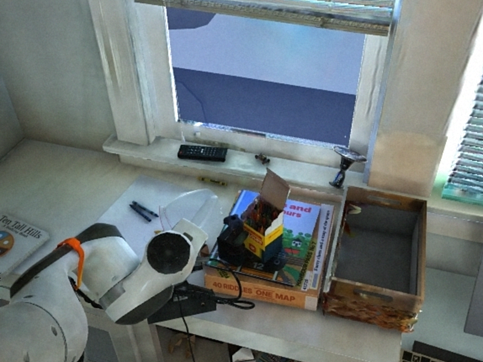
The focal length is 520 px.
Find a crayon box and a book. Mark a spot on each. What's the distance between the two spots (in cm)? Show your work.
Crayon box: at (268, 245), depth ≈ 111.4 cm
Book: at (28, 235), depth ≈ 126.0 cm
Offset across the image ≈ 58.2 cm
Depth offset = 126.0 − 111.4 = 14.6 cm
Straight-line distance = √(offset across the image² + depth offset²) = √(58.2² + 14.6²) = 60.0 cm
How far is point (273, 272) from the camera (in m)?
1.12
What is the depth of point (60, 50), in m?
1.33
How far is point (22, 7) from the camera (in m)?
1.28
